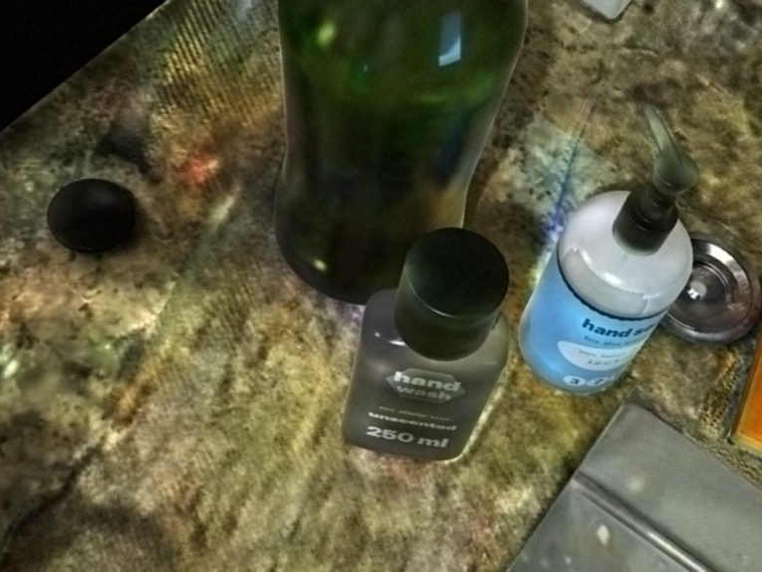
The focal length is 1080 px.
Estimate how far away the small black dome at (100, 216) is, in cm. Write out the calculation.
Actual size: about 4.9 cm
Edges: (46, 216), (136, 216)
Size in pixels = 136 - 46 = 90 px
Distance = focal length * actual size / size in pixels = 1080 * 4.9 / 90 = 58.8 cm
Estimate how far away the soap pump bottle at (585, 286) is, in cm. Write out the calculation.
Actual size: about 6.5 cm
Edges: (546, 264), (656, 326)
Size in pixels = sqrt((656 - 546)^2 + (326 - 264)^2) = 126 px
Distance = focal length * actual size / size in pixels = 1080 * 6.5 / 126 = 55.7 cm
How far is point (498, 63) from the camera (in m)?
0.47
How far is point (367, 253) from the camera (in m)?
0.58
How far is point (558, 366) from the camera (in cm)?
59.8
